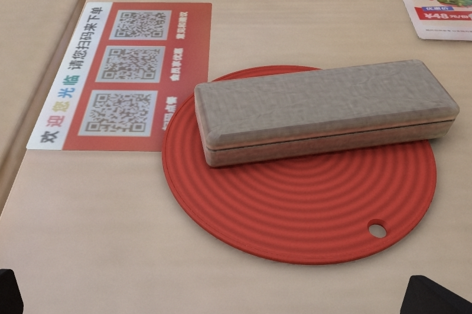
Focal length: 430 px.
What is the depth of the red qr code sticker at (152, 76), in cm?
34.5
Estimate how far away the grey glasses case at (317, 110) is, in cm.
28.0
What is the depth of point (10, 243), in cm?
24.6
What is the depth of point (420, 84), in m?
0.29
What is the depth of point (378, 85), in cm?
28.7
